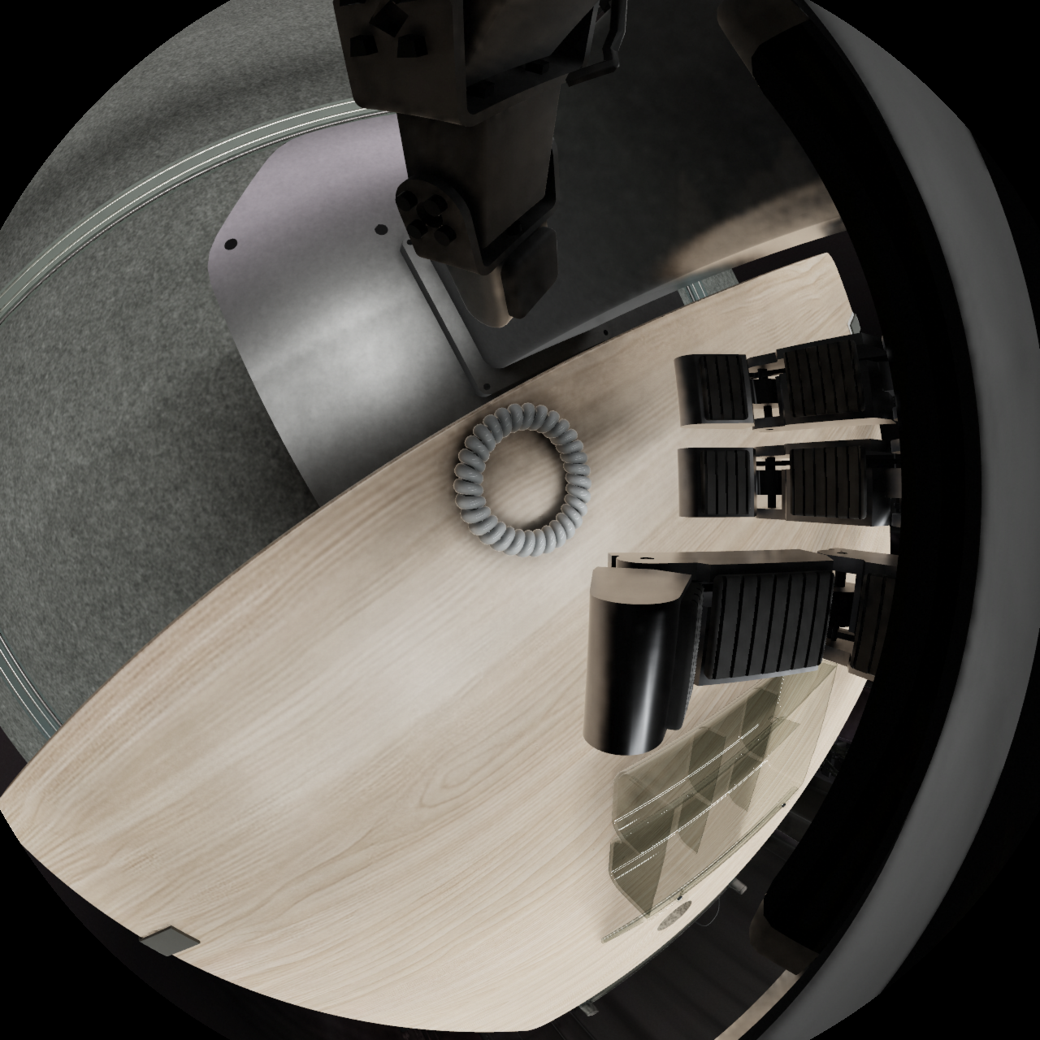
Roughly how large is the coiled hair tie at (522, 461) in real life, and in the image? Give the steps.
Physical span ≈ 5.2 cm
Edges: (522, 405), (522, 557)
Span in the image = 557 - 405 = 152 px
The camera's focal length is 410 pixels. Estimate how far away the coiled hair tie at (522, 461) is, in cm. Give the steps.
Depth = focal length · physical span / span in the image = 410 · 5.2 / 152 = 14.0 cm
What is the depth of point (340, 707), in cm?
12.2
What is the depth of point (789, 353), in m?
0.099
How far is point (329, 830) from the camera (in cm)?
12.0
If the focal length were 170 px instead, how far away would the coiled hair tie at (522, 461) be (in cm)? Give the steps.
Depth = focal length · physical span / span in the image = 170 · 5.2 / 152 = 5.8 cm
